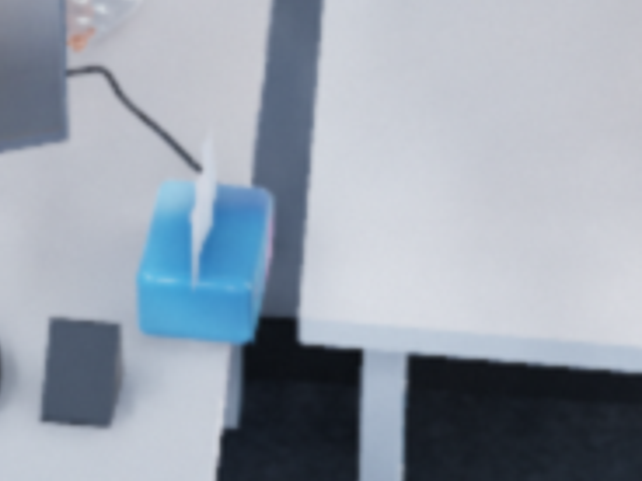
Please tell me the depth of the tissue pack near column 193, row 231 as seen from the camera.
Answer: 2.42 metres
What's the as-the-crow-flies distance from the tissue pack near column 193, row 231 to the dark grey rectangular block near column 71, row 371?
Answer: 0.13 metres
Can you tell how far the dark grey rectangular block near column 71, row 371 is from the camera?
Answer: 2.42 metres
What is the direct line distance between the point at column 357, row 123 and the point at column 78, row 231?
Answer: 0.25 metres
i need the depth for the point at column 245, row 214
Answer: 2.51 metres
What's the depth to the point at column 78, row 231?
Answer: 2.59 metres
